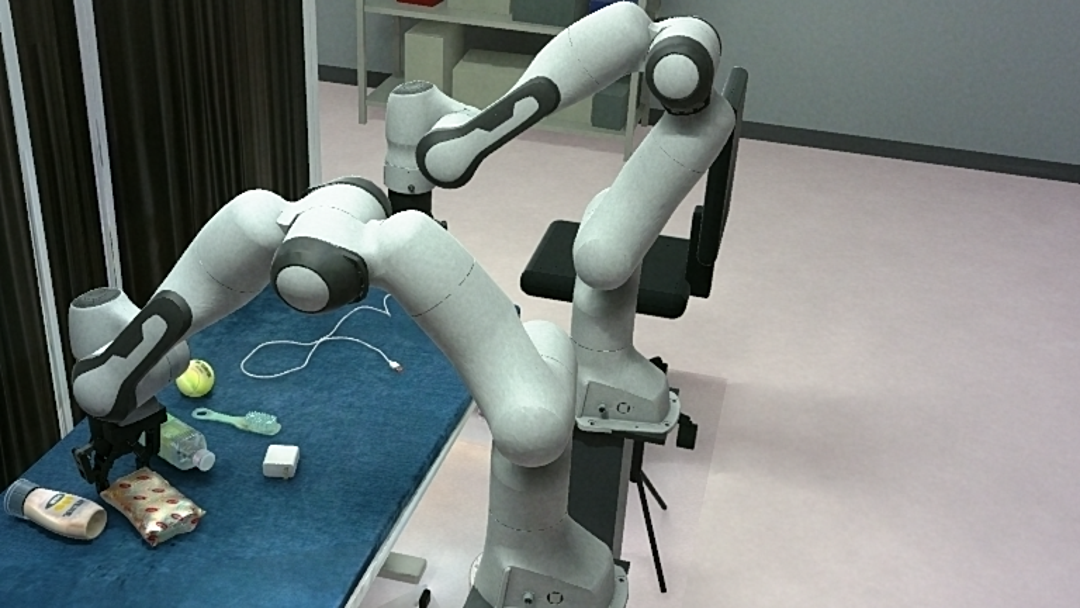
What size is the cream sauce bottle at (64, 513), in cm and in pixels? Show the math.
Real size ≈ 12.3 cm
Opposite edges: (24, 500), (103, 526)
Size in pixels = sqrt((103 - 24)^2 + (526 - 500)^2) = 83 px
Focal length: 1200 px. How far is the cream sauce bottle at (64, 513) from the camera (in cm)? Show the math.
Distance = focal length * real size / size in pixels = 1200 * 12.3 / 83 = 177.8 cm
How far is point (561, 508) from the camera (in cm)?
165.4
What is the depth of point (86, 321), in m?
1.703
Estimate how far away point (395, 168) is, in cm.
201.0
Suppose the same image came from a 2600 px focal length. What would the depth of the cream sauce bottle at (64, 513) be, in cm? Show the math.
Distance = focal length * real size / size in pixels = 2600 * 12.3 / 83 = 385.3 cm
